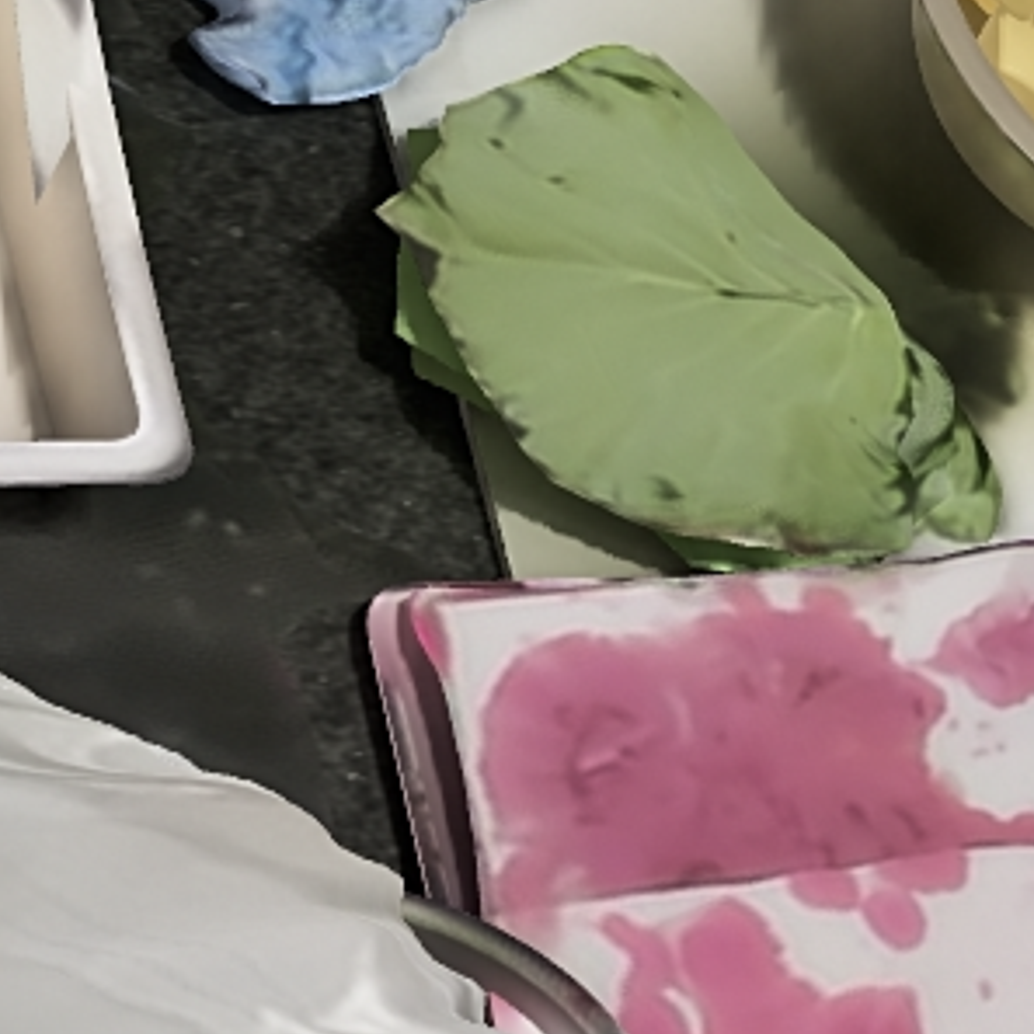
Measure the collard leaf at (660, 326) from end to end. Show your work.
Physical size ~ 25.1 cm
Endpoints: (456, 104), (871, 556)
Size in the image = sqrt((871 - 456)**2 + (556 - 104)**2) = 614 px
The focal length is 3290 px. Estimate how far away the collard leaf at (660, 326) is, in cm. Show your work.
Distance = focal length * physical size / size in the image = 3290 * 25.1 / 614 = 134.5 cm
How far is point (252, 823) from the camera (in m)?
1.055
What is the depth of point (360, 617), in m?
1.281
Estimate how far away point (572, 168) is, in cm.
135.7
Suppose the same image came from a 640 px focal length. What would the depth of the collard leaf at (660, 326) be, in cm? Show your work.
Distance = focal length * physical size / size in the image = 640 * 25.1 / 614 = 26.2 cm
